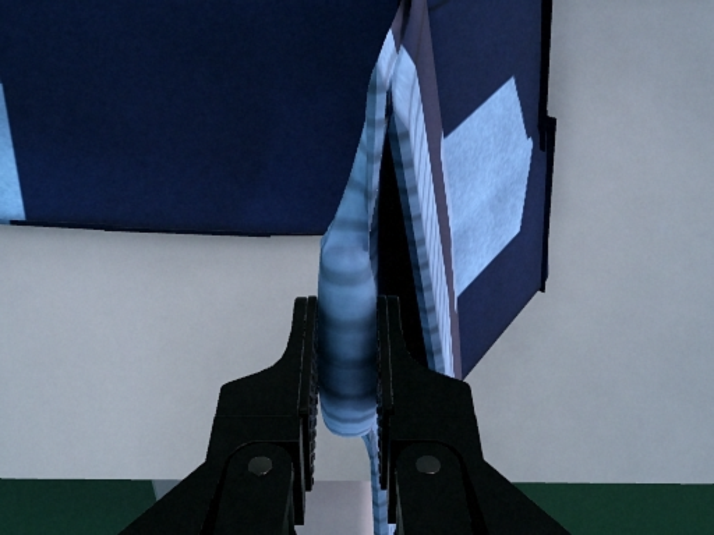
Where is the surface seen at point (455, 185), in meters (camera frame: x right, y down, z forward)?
(0.032, -0.027, 0.272)

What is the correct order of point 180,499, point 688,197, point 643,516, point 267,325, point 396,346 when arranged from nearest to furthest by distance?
1. point 180,499
2. point 396,346
3. point 688,197
4. point 267,325
5. point 643,516

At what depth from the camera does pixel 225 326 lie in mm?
460

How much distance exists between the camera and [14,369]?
18.96 inches

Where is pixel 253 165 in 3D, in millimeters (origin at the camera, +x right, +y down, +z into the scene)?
(-51, -50, 404)

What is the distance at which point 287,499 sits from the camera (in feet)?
0.407

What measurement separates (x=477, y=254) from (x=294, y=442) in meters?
0.182

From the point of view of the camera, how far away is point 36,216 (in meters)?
0.423

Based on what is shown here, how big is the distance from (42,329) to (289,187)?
173 mm

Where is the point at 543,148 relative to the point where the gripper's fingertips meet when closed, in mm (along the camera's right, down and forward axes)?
(76, -59, 149)

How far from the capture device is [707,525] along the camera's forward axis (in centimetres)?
149.0

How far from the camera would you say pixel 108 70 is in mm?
385

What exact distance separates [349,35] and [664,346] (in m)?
0.242

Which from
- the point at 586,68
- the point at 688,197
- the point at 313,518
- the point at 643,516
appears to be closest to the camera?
the point at 586,68

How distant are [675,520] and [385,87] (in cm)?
152.6

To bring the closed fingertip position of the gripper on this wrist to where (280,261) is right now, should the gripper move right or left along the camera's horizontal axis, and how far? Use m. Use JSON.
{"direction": "left", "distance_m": 0.039}

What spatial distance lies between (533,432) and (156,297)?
0.231 metres

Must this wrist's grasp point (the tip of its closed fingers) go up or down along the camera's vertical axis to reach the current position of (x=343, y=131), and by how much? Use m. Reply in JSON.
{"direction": "up", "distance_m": 0.077}

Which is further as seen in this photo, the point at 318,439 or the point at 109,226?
the point at 318,439

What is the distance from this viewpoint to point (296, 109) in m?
0.389

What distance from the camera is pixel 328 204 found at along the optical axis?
0.412 metres

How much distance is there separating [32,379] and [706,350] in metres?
0.385

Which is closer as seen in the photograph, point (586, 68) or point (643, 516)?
point (586, 68)

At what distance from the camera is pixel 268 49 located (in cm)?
37.7

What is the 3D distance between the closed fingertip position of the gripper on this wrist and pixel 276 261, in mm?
266

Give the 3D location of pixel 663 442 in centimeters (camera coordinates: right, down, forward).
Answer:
(18.0, 10.3, 48.4)

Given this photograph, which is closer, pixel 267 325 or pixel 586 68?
pixel 586 68
